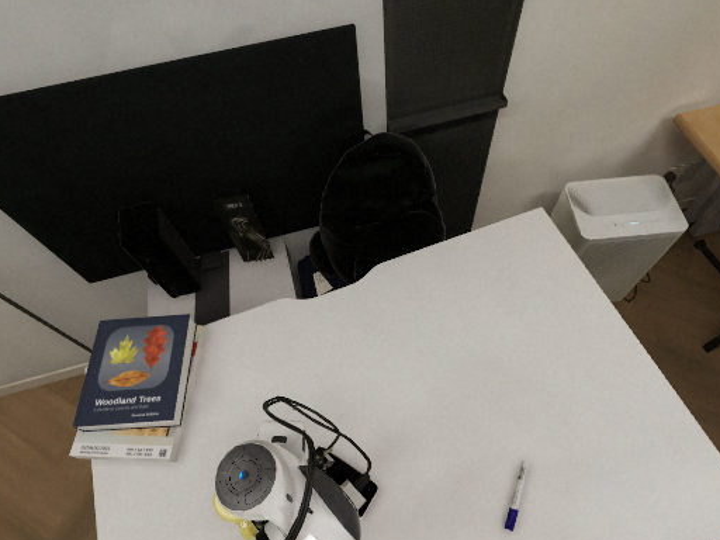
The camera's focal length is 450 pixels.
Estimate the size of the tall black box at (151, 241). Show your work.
Actual span: about 30.1 cm
Endpoints: (125, 206), (189, 293)
Apparent span = sqrt((189 - 125)^2 + (293 - 206)^2) = 108 px
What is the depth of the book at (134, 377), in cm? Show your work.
Actual span: about 23.9 cm
Endpoints: (126, 430), (144, 318)
Apparent span = sqrt((144 - 126)^2 + (430 - 318)^2) = 113 px
Distance from the camera = focal length * actual span / apparent span = 450 * 23.9 / 113 = 95.2 cm
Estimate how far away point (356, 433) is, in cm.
95.2
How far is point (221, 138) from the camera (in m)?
1.06
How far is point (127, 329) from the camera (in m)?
1.01
